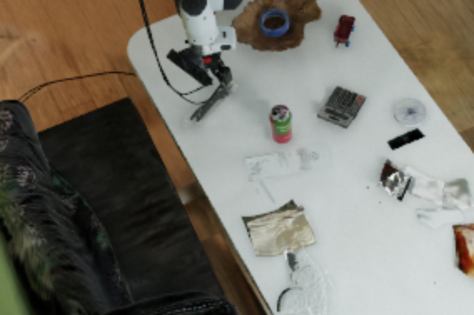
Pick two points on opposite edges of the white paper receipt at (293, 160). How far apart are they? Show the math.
True size ~ 24.4 cm
Edges: (247, 169), (328, 154)
Size in the image = sqrt((328 - 247)**2 + (169 - 154)**2) = 82 px
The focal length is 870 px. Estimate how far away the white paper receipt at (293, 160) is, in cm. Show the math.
Depth = focal length * true size / size in the image = 870 * 24.4 / 82 = 258.9 cm
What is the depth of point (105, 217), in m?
2.715
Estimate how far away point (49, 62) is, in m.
3.607
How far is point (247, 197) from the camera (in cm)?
252.1
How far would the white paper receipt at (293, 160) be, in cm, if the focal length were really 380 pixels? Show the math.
Depth = focal length * true size / size in the image = 380 * 24.4 / 82 = 113.1 cm
